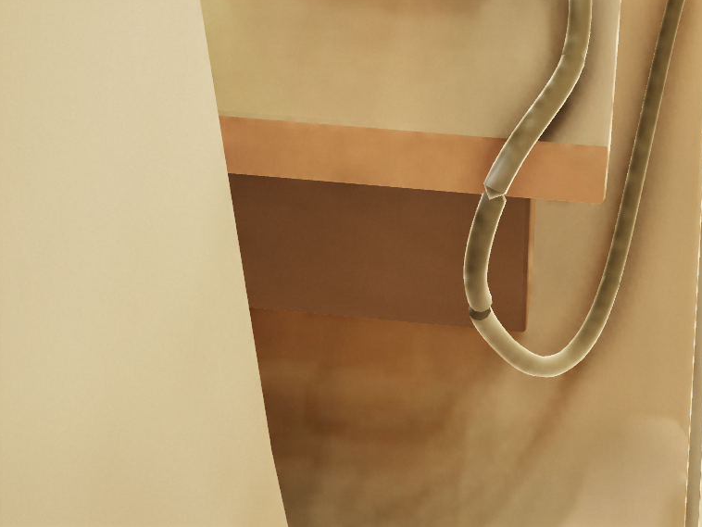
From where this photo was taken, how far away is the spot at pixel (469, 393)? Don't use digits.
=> five hundred forty-one millimetres
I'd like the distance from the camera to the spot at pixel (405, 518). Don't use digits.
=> five hundred twenty-four millimetres
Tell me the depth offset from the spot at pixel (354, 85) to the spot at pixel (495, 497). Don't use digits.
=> eighty-seven millimetres
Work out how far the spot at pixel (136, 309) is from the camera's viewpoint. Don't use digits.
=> two hundred ninety-three millimetres
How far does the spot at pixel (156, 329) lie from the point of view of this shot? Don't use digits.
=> three hundred eight millimetres
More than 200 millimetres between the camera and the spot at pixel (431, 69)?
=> yes
